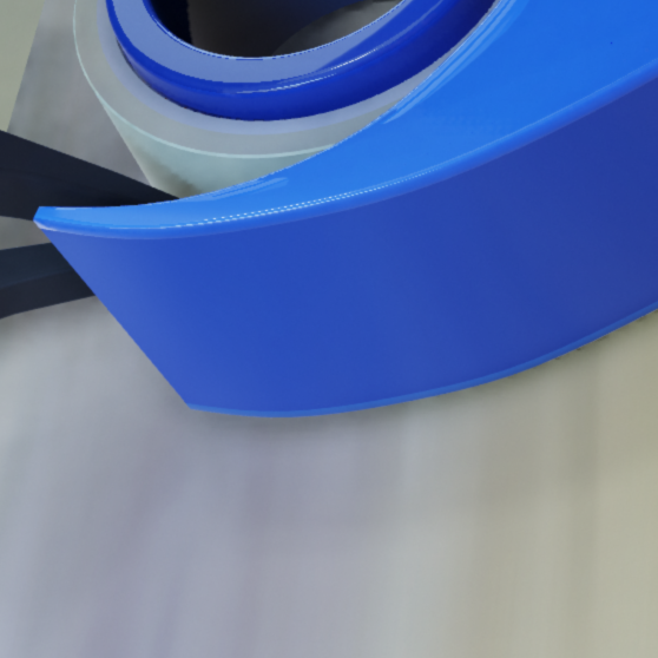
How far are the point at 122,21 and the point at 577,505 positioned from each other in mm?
114

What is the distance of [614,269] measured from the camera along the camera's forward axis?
30.1 cm

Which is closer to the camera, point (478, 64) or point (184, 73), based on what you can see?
point (478, 64)

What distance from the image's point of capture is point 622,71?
10.46 inches

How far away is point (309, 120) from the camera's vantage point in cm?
30.7

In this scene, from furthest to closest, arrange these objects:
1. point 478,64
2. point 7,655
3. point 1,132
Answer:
point 7,655, point 1,132, point 478,64

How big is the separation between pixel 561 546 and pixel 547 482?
0.01 meters

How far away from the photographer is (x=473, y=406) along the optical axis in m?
0.32

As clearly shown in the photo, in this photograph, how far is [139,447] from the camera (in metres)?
0.34

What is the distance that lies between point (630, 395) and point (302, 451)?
0.191ft

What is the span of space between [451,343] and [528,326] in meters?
0.01

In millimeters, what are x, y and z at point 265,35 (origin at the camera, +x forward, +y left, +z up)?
(374, 13, 58)

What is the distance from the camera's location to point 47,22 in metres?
0.42

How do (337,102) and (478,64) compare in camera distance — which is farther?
(337,102)

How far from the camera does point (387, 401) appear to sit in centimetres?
32.1

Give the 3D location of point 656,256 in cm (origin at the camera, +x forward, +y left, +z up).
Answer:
(30.2, -5.3, 1.2)

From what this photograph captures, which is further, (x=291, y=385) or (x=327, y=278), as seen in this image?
(x=291, y=385)

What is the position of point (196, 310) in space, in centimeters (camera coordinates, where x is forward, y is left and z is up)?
(29.9, 2.1, 0.3)

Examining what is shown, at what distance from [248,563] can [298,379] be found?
0.03m

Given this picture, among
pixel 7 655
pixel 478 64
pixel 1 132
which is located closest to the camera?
pixel 478 64

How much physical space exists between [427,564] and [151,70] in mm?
94

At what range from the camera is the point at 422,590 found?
30.3 cm

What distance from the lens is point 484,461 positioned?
312mm
